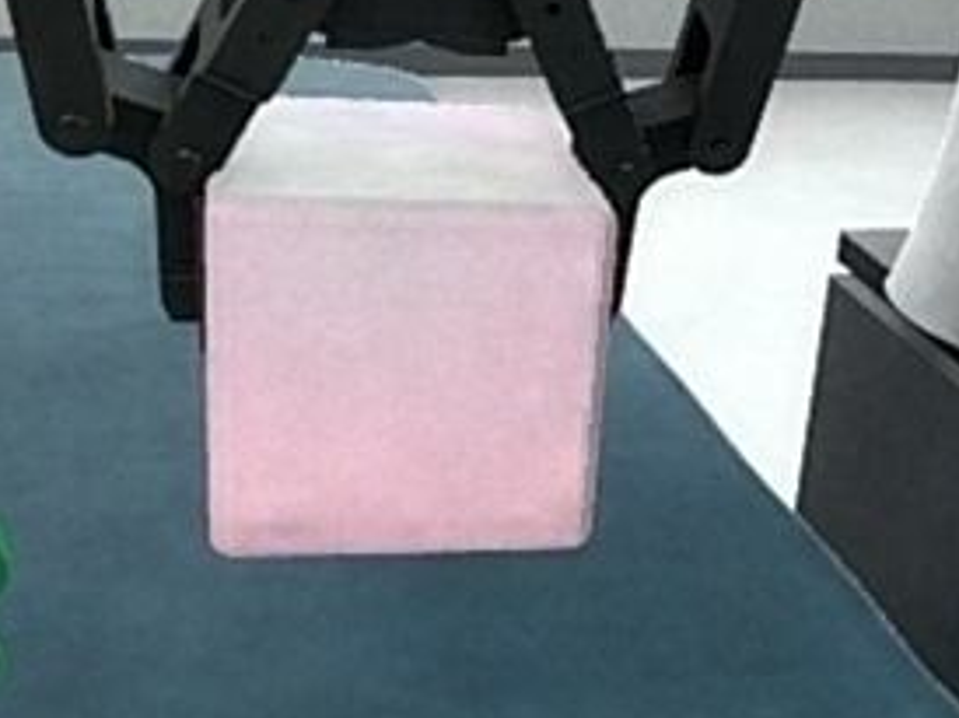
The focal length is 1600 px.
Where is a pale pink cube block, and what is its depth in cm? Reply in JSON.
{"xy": [453, 344], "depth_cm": 28.4}
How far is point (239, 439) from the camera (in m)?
0.28
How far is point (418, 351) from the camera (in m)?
0.28
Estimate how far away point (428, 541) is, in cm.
30.0
